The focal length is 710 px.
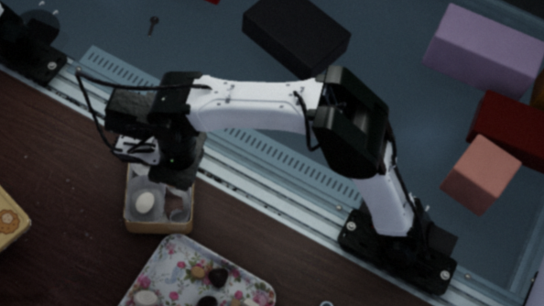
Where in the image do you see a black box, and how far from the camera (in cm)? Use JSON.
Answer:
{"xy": [299, 37], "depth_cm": 135.8}

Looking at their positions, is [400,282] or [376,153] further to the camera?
[400,282]

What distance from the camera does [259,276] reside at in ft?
3.963

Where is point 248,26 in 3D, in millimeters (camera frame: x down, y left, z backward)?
(-246, 45, -1387)

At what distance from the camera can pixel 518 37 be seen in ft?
4.439

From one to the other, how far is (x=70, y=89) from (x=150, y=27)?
202 mm

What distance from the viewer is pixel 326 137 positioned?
85.4 centimetres

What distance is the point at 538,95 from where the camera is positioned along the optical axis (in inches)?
53.34

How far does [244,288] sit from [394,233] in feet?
0.911

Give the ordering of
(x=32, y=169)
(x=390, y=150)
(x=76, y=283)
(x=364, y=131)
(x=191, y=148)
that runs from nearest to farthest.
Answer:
1. (x=364, y=131)
2. (x=390, y=150)
3. (x=191, y=148)
4. (x=76, y=283)
5. (x=32, y=169)

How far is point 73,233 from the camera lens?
3.976 feet

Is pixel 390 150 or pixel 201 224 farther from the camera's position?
pixel 201 224

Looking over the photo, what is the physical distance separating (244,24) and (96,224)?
480 millimetres

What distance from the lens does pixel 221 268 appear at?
1190 mm

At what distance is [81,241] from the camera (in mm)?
1207

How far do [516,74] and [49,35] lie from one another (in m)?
0.907

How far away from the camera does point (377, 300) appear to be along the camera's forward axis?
1207 mm

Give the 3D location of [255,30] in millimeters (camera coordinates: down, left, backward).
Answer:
(-236, 33, -1381)
